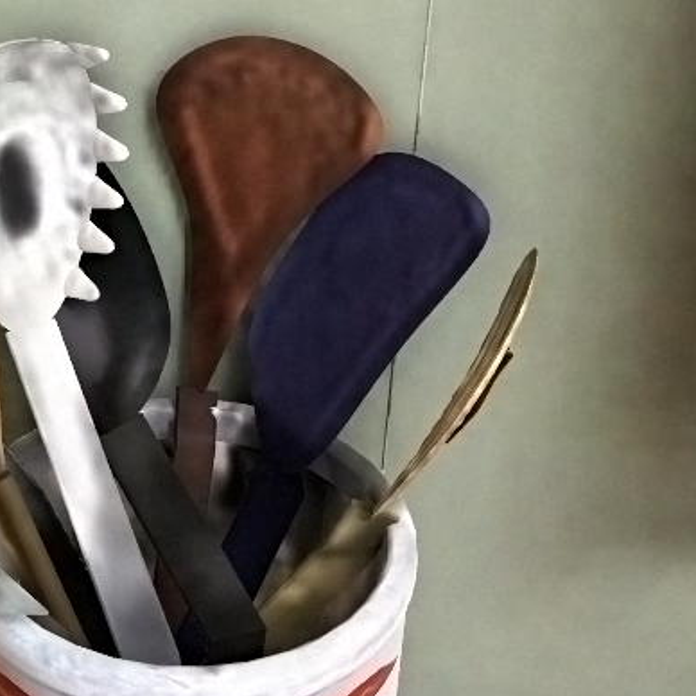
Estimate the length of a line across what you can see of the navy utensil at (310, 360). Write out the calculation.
True size ~ 4.5 cm
Edge pixels: (252, 323), (365, 396)
Size in pixels = sqrt((365 - 252)**2 + (396 - 323)**2) = 135 px
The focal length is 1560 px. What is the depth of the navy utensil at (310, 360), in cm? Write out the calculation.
Depth = focal length * true size / size in pixels = 1560 * 4.5 / 135 = 52.0 cm
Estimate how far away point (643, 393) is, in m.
0.523
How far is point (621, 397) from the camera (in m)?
0.524
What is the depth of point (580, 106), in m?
0.482
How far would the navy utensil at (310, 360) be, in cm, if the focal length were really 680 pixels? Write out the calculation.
Depth = focal length * true size / size in pixels = 680 * 4.5 / 135 = 22.7 cm
